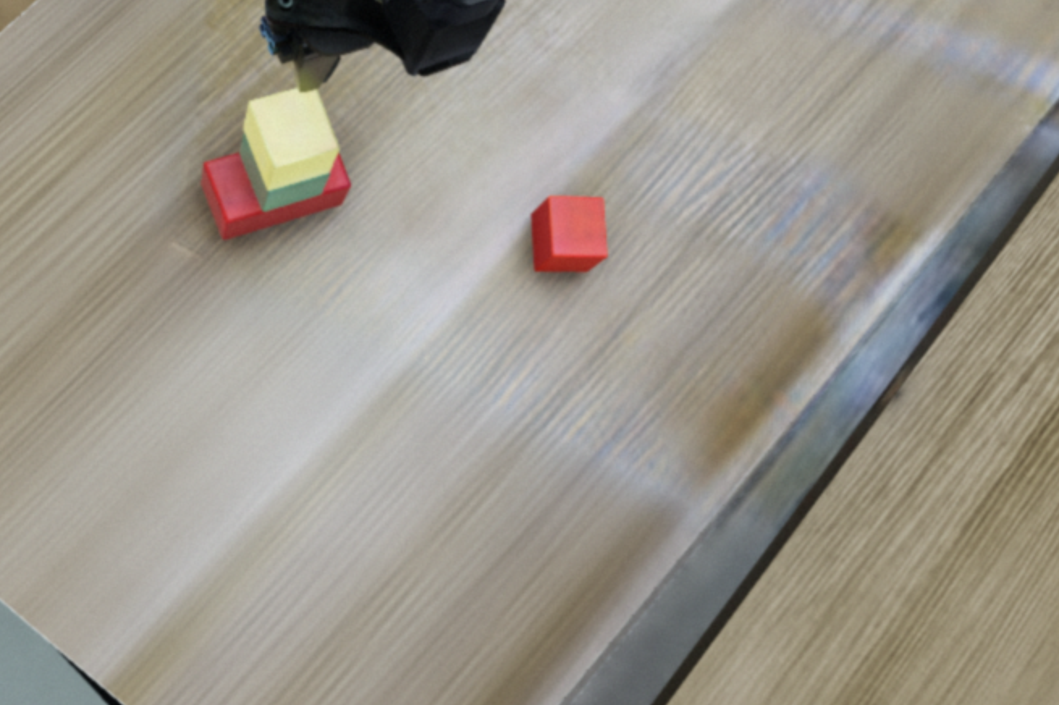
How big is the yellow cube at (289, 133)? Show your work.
Actual size ≈ 3.9 cm
Endpoints: (278, 94), (303, 180)
Size in pixels = sqrt((303 - 278)^2 + (180 - 94)^2) = 90 px
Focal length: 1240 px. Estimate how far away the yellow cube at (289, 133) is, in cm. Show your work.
Depth = focal length * actual size / size in pixels = 1240 * 3.9 / 90 = 53.7 cm
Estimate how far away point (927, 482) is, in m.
0.528
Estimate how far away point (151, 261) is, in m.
0.574
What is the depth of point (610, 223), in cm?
64.2
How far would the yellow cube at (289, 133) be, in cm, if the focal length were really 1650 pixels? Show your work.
Depth = focal length * actual size / size in pixels = 1650 * 3.9 / 90 = 71.5 cm
